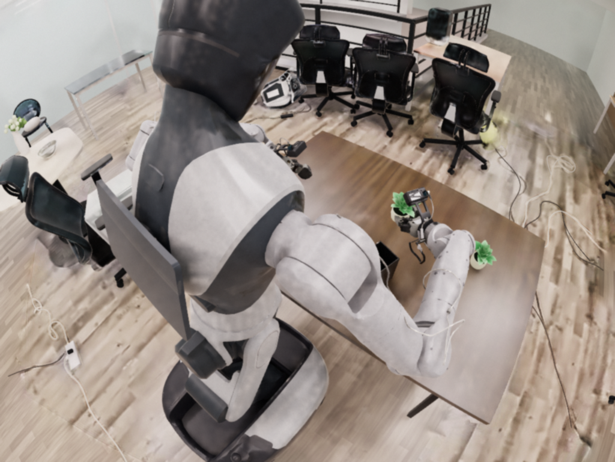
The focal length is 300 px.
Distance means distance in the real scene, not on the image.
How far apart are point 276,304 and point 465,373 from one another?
1.961 ft

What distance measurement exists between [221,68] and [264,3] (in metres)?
0.098

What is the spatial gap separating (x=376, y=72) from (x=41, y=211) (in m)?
2.561

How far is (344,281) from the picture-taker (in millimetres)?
384

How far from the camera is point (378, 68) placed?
87.78 inches

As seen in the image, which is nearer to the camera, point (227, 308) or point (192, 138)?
point (192, 138)

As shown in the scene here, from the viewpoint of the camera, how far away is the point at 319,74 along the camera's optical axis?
252.4 centimetres

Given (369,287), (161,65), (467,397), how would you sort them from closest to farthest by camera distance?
(161,65) → (369,287) → (467,397)

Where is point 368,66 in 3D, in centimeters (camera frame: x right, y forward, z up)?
(51.5, 225.3, 138.7)

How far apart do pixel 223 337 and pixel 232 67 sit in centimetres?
59.4

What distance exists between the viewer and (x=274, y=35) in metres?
0.332

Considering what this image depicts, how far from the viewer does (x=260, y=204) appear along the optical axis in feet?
1.282

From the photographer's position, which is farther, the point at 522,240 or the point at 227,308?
the point at 522,240

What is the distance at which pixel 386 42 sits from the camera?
6.289 feet

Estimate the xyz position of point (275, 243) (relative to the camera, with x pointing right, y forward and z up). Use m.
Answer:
(-0.045, 0.421, -0.018)

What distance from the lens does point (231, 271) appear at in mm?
437

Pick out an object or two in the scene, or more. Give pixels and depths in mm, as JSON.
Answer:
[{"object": "green plant", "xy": [478, 261], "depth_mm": 900}, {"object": "chair", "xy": [41, 204], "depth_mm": 1179}]

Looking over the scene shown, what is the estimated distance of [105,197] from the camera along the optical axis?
41.8cm
